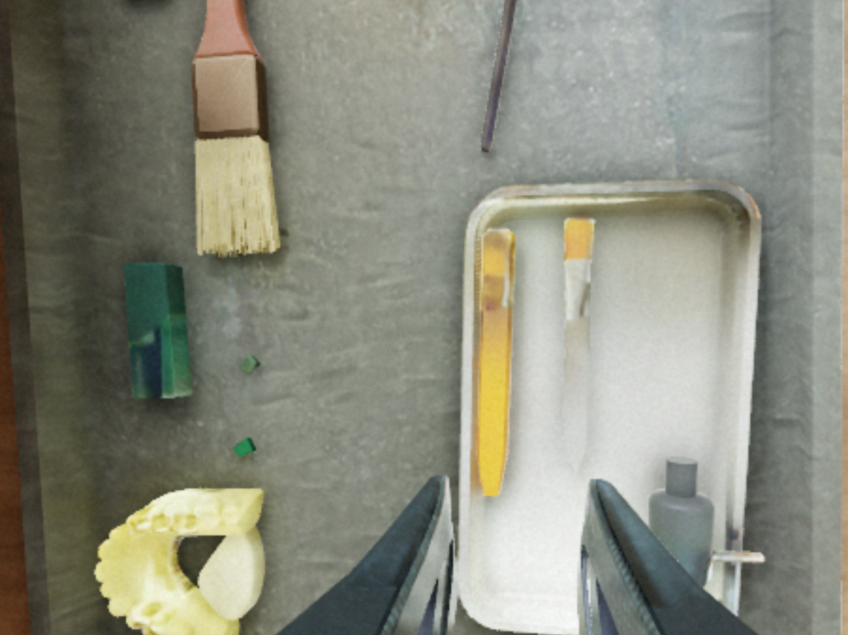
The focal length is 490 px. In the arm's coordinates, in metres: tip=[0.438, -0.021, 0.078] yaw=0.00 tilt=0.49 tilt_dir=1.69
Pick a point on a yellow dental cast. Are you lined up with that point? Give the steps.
Yellow dental cast: pixel (175, 604)
Where the gripper would land: (526, 433)
Error right in the image ≈ -0.130 m
Error up in the image ≈ -0.066 m
Image right, in the arm's axes = (cos(yaw), sin(yaw)) = (cos(0.00), sin(0.00)) = (1.000, 0.000)
Image up, in the arm's axes = (-sin(yaw), cos(yaw)) = (0.000, 1.000)
Move = error right · image right + error up · image up = -0.130 · (1.000, 0.000) + (-0.066) · (0.000, 1.000) = (-0.130, -0.066) m
Target = tip + move = (0.438, -0.021) + (-0.130, -0.066) = (0.308, -0.087) m
Length of the move = √((-0.130)² + (-0.066)²) = 0.146 m
Lined up (within 0.02 m)? 0.146 ≥ 0.02, so no
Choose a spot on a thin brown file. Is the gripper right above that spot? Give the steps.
Thin brown file: pixel (486, 139)
Where the gripper would land: (526, 433)
Error right in the image ≈ -0.015 m
Error up in the image ≈ 0.103 m
Image right, in the arm's axes = (cos(yaw), sin(yaw)) = (cos(0.00), sin(0.00)) = (1.000, 0.000)
Image up, in the arm's axes = (-sin(yaw), cos(yaw)) = (0.000, 1.000)
Move = error right · image right + error up · image up = -0.015 · (1.000, 0.000) + 0.103 · (0.000, 1.000) = (-0.015, 0.103) m
Target = tip + move = (0.438, -0.021) + (-0.015, 0.103) = (0.423, 0.082) m
Length of the move = √((-0.015)² + 0.103²) = 0.104 m
Lined up (within 0.02 m)? 0.104 ≥ 0.02, so no
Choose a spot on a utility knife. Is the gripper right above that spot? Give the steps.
Utility knife: pixel (495, 348)
Where the gripper would land: (526, 433)
Error right in the image ≈ -0.010 m
Error up in the image ≈ 0.031 m
Image right, in the arm's axes = (cos(yaw), sin(yaw)) = (cos(0.00), sin(0.00)) = (1.000, 0.000)
Image up, in the arm's axes = (-sin(yaw), cos(yaw)) = (0.000, 1.000)
Move = error right · image right + error up · image up = -0.010 · (1.000, 0.000) + 0.031 · (0.000, 1.000) = (-0.010, 0.031) m
Target = tip + move = (0.438, -0.021) + (-0.010, 0.031) = (0.428, 0.010) m
Length of the move = √((-0.010)² + 0.031²) = 0.033 m
Lined up (within 0.02 m)? 0.033 ≥ 0.02, so no
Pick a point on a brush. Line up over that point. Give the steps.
Brush: pixel (224, 104)
Where the gripper would land: (526, 433)
Error right in the image ≈ -0.107 m
Error up in the image ≈ 0.116 m
Image right, in the arm's axes = (cos(yaw), sin(yaw)) = (cos(0.00), sin(0.00)) = (1.000, 0.000)
Image up, in the arm's axes = (-sin(yaw), cos(yaw)) = (0.000, 1.000)
Move = error right · image right + error up · image up = -0.107 · (1.000, 0.000) + 0.116 · (0.000, 1.000) = (-0.107, 0.116) m
Target = tip + move = (0.438, -0.021) + (-0.107, 0.116) = (0.331, 0.095) m
Length of the move = √((-0.107)² + 0.116²) = 0.158 m
Already lined up (within 0.02 m)? 0.158 ≥ 0.02, so no
